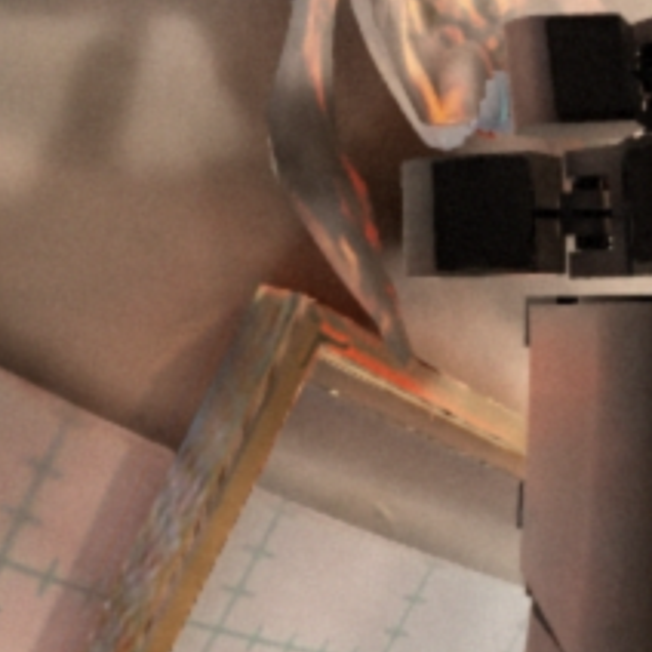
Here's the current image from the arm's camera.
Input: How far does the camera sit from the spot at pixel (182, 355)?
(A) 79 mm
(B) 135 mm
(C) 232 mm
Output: B
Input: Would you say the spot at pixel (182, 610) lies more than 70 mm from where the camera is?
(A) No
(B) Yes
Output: B
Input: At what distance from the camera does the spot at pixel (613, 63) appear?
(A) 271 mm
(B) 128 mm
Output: B
